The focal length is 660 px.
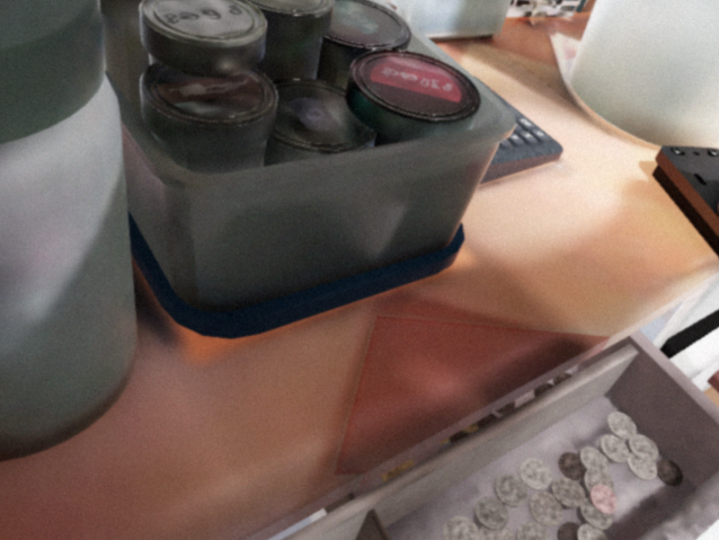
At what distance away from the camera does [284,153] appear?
1.042ft

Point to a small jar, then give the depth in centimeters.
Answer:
(445, 94), 34.7 centimeters

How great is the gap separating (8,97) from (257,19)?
164 mm

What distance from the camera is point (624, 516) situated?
1.442ft

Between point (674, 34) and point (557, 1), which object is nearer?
point (674, 34)

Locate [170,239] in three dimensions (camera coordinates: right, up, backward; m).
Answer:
(-0.084, 0.014, -0.304)

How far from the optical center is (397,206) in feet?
1.12

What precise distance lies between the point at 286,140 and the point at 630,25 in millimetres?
356

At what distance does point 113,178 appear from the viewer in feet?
0.74

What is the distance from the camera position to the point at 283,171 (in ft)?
0.93

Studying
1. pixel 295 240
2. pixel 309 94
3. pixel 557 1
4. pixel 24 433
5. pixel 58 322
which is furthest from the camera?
pixel 557 1

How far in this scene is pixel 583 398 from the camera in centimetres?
47.7

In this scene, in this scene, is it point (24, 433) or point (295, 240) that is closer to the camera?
point (24, 433)

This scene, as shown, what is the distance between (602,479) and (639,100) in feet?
1.02

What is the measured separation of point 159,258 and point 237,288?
1.84 inches

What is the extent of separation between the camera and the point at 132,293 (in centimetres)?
28.0

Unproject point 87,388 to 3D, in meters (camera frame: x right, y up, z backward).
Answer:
(-0.105, -0.046, -0.266)

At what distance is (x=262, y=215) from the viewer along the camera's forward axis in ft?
0.97
